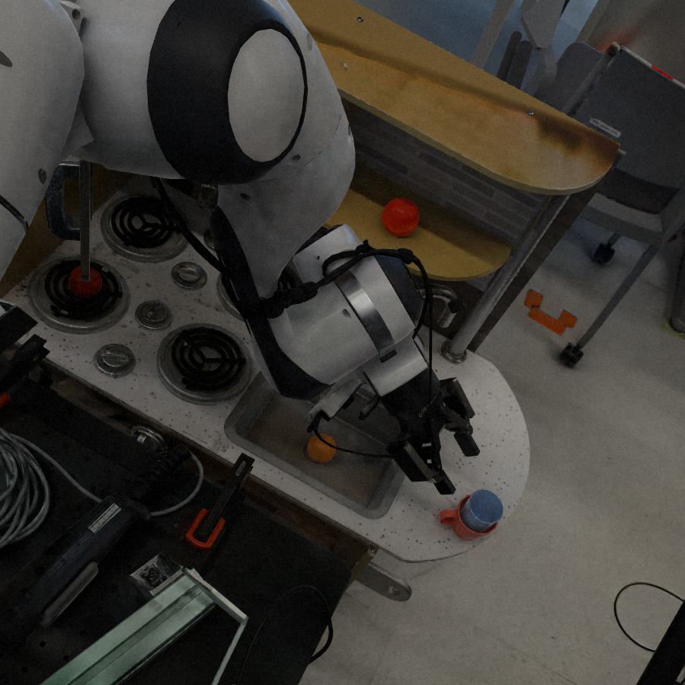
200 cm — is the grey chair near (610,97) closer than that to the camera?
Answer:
yes
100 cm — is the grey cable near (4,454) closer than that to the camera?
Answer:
yes
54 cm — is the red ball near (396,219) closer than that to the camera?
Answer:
no
